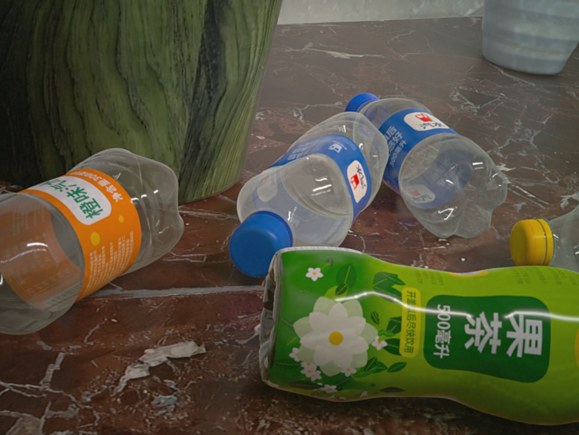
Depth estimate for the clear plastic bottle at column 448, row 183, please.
It's about 57.6 centimetres away.
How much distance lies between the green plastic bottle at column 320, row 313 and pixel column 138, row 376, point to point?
Roughly 9.1 centimetres.
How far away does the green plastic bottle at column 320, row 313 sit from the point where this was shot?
39.4 centimetres, roughly.
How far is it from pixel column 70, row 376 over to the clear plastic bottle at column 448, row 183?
Roughly 26.4 centimetres.
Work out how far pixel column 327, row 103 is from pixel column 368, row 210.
The distance is about 21.2 centimetres.
